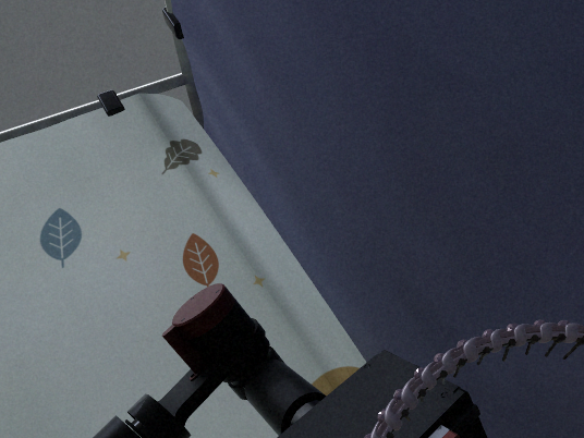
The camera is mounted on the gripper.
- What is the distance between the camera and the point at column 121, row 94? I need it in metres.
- Maybe 0.810 m.
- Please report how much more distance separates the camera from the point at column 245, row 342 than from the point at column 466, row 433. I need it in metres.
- Approximately 0.152 m.
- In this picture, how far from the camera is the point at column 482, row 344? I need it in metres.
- Roughly 0.121 m from the viewpoint.
